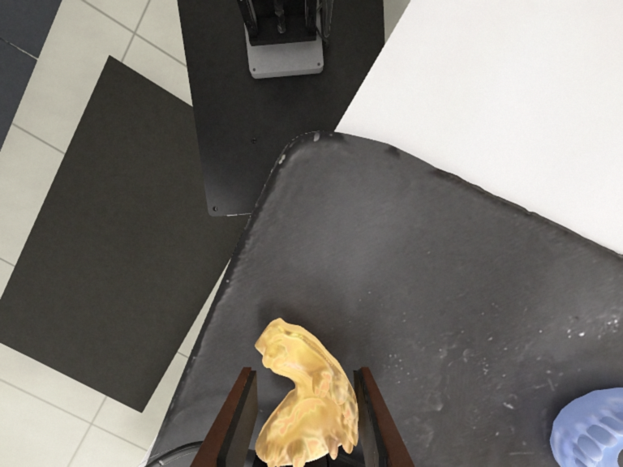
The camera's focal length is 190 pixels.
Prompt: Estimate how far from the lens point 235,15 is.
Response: Depth: 42.9 centimeters.

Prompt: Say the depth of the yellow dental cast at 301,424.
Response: 9.6 centimeters or so.

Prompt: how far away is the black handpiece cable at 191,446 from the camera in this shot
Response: Roughly 10.4 centimeters.

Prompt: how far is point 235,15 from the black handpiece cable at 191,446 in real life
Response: My estimate is 70.6 centimeters.

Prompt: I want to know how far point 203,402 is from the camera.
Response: Close to 12.3 centimeters.

